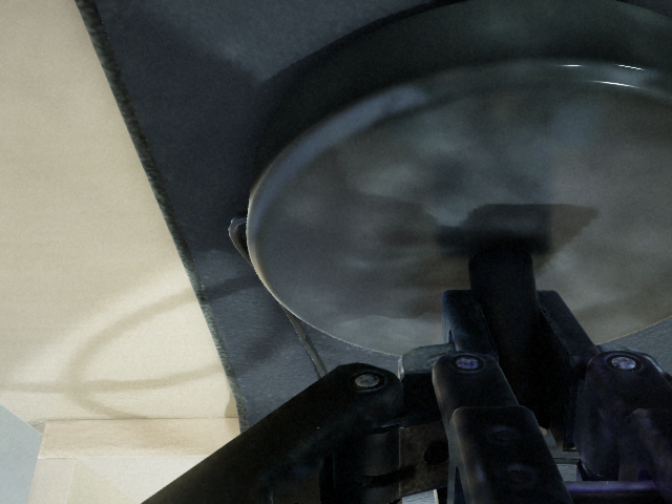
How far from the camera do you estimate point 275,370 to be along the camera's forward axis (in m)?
0.28

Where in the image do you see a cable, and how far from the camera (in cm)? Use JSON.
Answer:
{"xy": [308, 341], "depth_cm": 25.0}

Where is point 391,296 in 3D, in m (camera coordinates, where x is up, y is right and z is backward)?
(-0.012, 0.014, -0.181)

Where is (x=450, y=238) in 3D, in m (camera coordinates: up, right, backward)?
(0.003, 0.026, -0.158)

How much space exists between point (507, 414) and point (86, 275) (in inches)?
6.51

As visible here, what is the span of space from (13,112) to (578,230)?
132 mm

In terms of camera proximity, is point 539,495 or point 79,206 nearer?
point 539,495

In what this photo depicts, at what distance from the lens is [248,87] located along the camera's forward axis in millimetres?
152

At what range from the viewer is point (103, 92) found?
0.16 m

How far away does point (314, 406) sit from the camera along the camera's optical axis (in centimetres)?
11.1

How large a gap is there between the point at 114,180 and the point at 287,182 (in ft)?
0.21

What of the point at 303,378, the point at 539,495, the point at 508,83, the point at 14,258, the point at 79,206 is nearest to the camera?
the point at 539,495

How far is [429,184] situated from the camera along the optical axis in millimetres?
141

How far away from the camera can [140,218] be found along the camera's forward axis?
199 mm

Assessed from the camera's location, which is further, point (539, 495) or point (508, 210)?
point (508, 210)

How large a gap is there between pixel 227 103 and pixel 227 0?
2.8 centimetres

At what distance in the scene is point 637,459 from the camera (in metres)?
0.10

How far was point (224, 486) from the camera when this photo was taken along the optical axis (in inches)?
3.64
